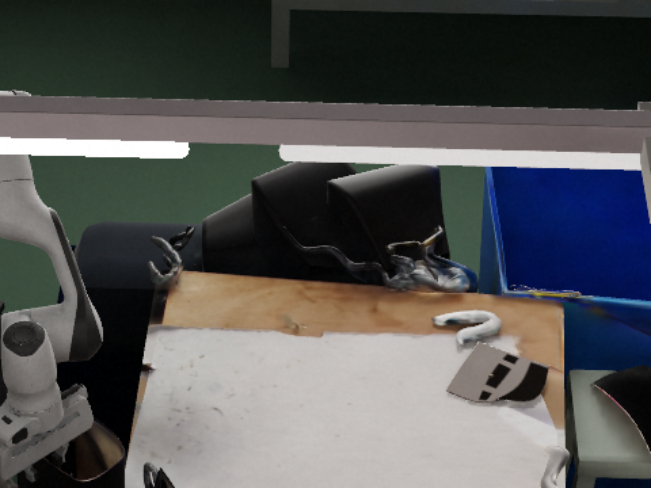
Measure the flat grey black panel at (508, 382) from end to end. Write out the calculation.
Real size ≈ 16.2 cm
Opposite edges: (461, 366), (540, 394)
Size in the image = √((540 - 461)² + (394 - 366)²) = 84 px
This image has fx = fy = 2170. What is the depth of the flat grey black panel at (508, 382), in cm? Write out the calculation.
Depth = focal length × real size / size in the image = 2170 × 16.2 / 84 = 418.5 cm
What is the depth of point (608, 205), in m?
4.730
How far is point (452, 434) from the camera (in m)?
4.028
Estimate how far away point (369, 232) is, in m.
4.373
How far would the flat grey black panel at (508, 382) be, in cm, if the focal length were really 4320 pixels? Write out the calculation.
Depth = focal length × real size / size in the image = 4320 × 16.2 / 84 = 833.1 cm
